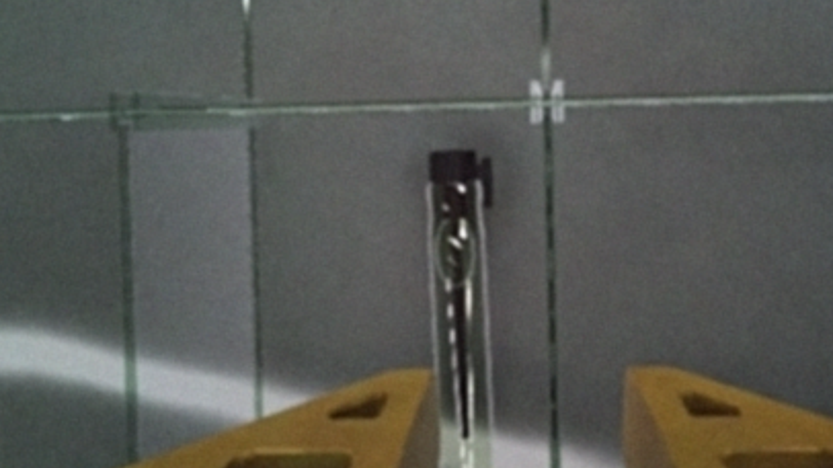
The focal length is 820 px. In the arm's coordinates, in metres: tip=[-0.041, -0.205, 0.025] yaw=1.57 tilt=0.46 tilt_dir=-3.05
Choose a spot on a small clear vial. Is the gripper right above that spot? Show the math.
Small clear vial: at (454, 249)
Going straight down, the gripper lands at: (531, 334)
Offset right in the picture ≈ -0.011 m
Offset up in the picture ≈ 0.015 m
Picture right, in the arm's axes = (cos(yaw), sin(yaw)) = (cos(1.57), sin(1.57)) = (0.001, 1.000)
Picture up, in the arm's axes = (-sin(yaw), cos(yaw)) = (-1.000, 0.001)
Move = offset right × picture right + offset up × picture up = -0.011 × (0.001, 1.000) + 0.015 × (-1.000, 0.001) = (-0.015, -0.011) m
Target = tip + move = (-0.041, -0.205) + (-0.015, -0.011) = (-0.056, -0.216) m
Length of the move = √((-0.015)² + (-0.011)²) = 0.019 m
Lined up (within 0.02 m)? 0.019 < 0.02, so yes
